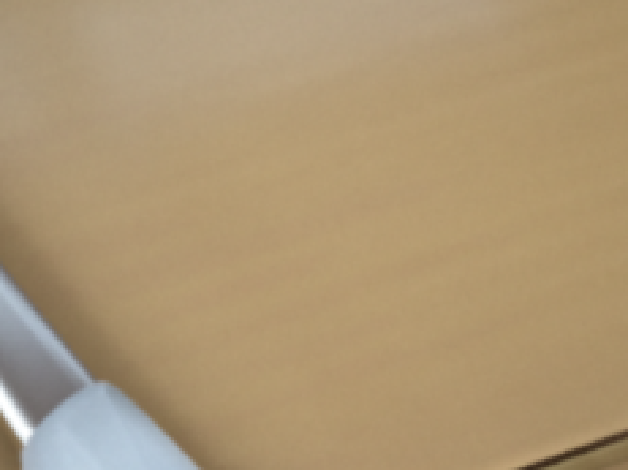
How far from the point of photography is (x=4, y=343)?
138mm

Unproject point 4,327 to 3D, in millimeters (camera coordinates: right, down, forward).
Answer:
(-23, 7, 139)

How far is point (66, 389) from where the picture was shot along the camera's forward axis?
0.442ft

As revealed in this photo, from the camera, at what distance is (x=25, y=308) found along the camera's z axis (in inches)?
5.52

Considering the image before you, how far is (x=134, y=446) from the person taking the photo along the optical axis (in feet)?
0.423

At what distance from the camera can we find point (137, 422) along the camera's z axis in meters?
0.131

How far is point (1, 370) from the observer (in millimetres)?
136

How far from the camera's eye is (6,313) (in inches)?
5.50

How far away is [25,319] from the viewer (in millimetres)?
139

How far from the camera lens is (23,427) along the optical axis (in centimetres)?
13.2
